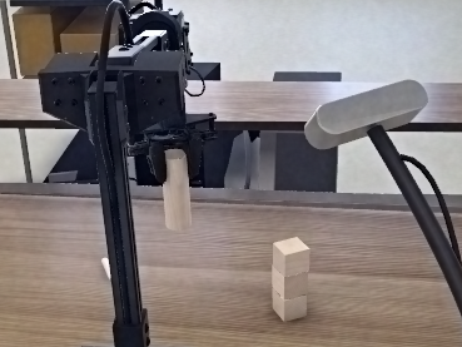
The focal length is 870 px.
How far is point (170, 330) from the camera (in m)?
0.98
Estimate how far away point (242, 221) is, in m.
1.19
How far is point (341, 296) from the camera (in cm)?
101.5
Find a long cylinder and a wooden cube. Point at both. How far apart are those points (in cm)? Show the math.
Long cylinder: at (180, 207), depth ≈ 97.8 cm
Wooden cube: at (293, 262), depth ≈ 94.3 cm
Gap in the image plane ≈ 13.6 cm
Depth gap = 97.8 - 94.3 = 3.5 cm
Total distance = sqrt(gap in the image plane^2 + depth gap^2) = sqrt(13.6^2 + 3.5^2) = 14.0 cm
